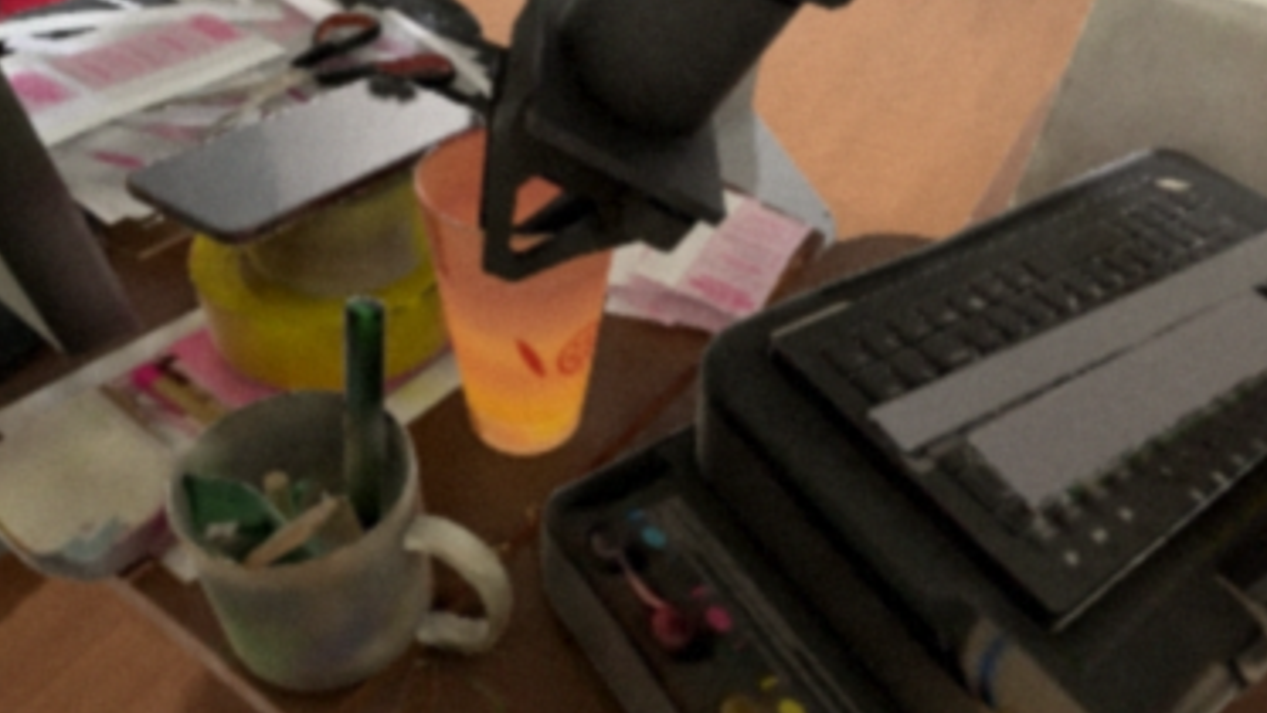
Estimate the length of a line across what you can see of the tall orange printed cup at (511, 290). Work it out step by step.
Real size: about 7.2 cm
Opposite edges: (445, 306), (611, 266)
Size in the image = sqrt((611 - 445)^2 + (306 - 266)^2) = 171 px
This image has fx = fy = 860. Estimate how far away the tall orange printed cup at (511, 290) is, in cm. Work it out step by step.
Depth = focal length * real size / size in the image = 860 * 7.2 / 171 = 36.2 cm
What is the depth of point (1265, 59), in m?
0.540
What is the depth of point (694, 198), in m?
0.261
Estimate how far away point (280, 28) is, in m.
0.684
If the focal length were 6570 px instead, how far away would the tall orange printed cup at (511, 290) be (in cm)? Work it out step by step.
Depth = focal length * real size / size in the image = 6570 * 7.2 / 171 = 276.6 cm
